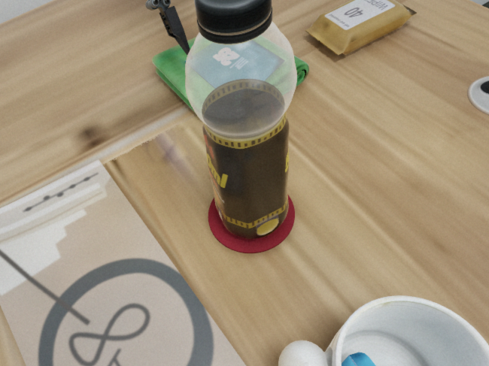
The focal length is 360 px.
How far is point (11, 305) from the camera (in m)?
0.36
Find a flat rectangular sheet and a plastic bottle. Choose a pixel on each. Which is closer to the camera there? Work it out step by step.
Flat rectangular sheet: pixel (85, 288), depth ≈ 36.2 cm
Plastic bottle: pixel (217, 73), depth ≈ 20.0 cm
Depths: 20.0 < 36.2
Answer: plastic bottle
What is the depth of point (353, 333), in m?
0.30
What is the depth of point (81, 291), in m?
0.36
